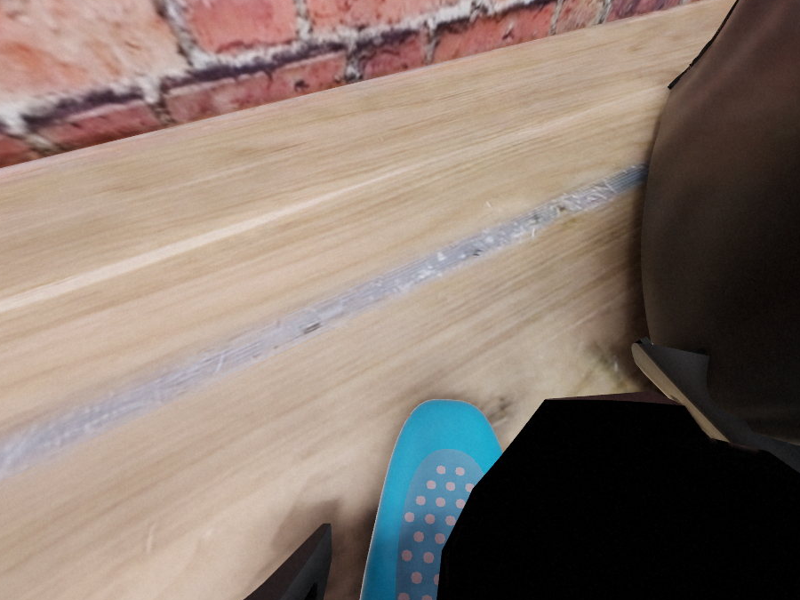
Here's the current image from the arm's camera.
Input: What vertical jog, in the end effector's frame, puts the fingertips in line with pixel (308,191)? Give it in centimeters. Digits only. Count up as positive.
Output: 15.4
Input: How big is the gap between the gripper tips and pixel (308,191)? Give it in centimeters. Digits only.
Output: 23.3
